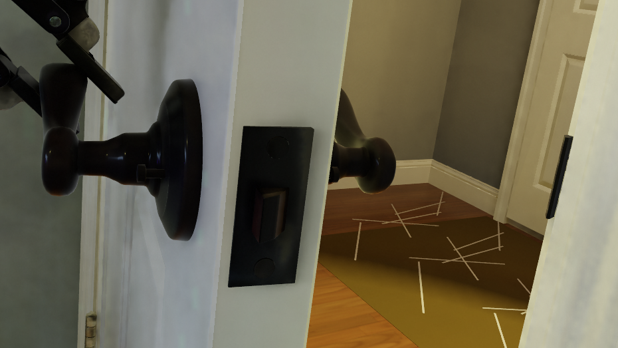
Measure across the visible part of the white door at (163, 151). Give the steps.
Physical size ≈ 14.2 cm
Opposite edges: (41, 153), (392, 148)
Apparent size = √((392 - 41)² + (153 - 148)²) = 351 px
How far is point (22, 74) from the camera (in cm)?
28.7
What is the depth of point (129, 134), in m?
0.241
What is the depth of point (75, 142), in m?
0.230
